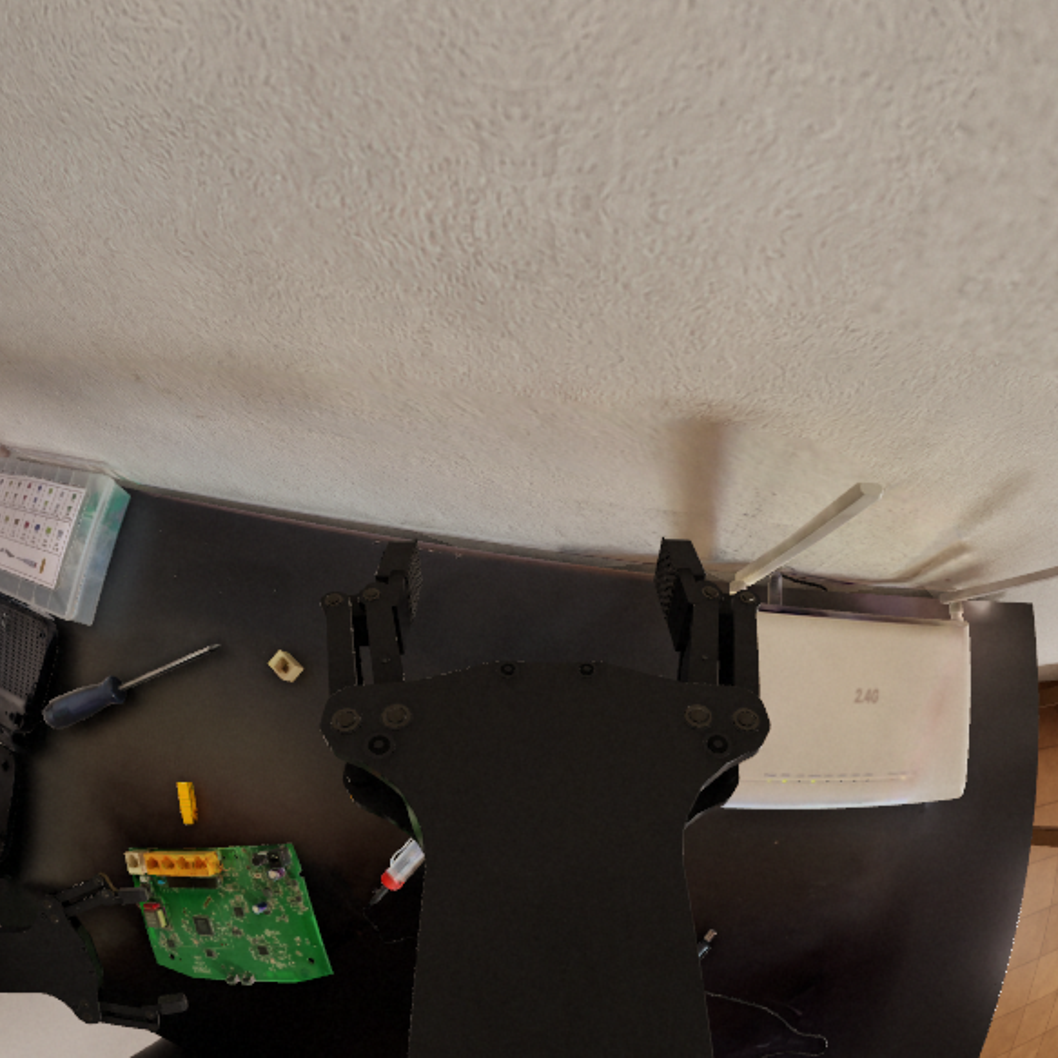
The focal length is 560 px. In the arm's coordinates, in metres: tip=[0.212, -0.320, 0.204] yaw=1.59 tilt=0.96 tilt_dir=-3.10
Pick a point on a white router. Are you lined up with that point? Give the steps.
White router: at (870, 715)
Going straight down, the gripper lands at: (537, 648)
Error right in the picture ~ 0.212 m
Error up in the picture ~ -0.064 m
Picture right, in the arm's axes = (cos(yaw), sin(yaw)) = (cos(1.59), sin(1.59)) = (-0.019, 1.000)
Picture up, in the arm's axes = (-sin(yaw), cos(yaw)) = (-1.000, -0.019)
Move = error right * picture right + error up * picture up = 0.212 * (-0.019, 1.000) + (-0.064) * (-1.000, -0.019) = (0.060, 0.213) m
Target = tip + move = (0.212, -0.320) + (0.060, 0.213) = (0.272, -0.107) m
Length of the move = sqrt(0.060**2 + 0.213**2) = 0.221 m
Lined up (within 0.02 m)? 0.221 >= 0.02, so no
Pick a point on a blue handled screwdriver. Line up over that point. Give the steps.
Blue handled screwdriver: at (77, 706)
Going straight down, the gripper lands at: (537, 648)
Error right in the picture ~ -0.346 m
Error up in the picture ~ -0.077 m
Picture right, in the arm's axes = (cos(yaw), sin(yaw)) = (cos(1.59), sin(1.59)) = (-0.019, 1.000)
Picture up, in the arm's axes = (-sin(yaw), cos(yaw)) = (-1.000, -0.019)
Move = error right * picture right + error up * picture up = -0.346 * (-0.019, 1.000) + (-0.077) * (-1.000, -0.019) = (0.084, -0.345) m
Target = tip + move = (0.212, -0.320) + (0.084, -0.345) = (0.296, -0.665) m
Length of the move = sqrt(0.084**2 + (-0.345)**2) = 0.355 m
Lined up before moving (within 0.02 m)? 0.355 >= 0.02, so no
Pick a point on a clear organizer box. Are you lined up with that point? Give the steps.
Clear organizer box: at (53, 529)
Going straight down, the gripper lands at: (537, 648)
Error right in the picture ~ -0.401 m
Error up in the picture ~ 0.061 m
Picture right, in the arm's axes = (cos(yaw), sin(yaw)) = (cos(1.59), sin(1.59)) = (-0.019, 1.000)
Picture up, in the arm's axes = (-sin(yaw), cos(yaw)) = (-1.000, -0.019)
Move = error right * picture right + error up * picture up = -0.401 * (-0.019, 1.000) + 0.061 * (-1.000, -0.019) = (-0.053, -0.402) m
Target = tip + move = (0.212, -0.320) + (-0.053, -0.402) = (0.159, -0.722) m
Length of the move = sqrt((-0.053)**2 + (-0.402)**2) = 0.405 m
Lined up (within 0.02 m)? 0.405 >= 0.02, so no
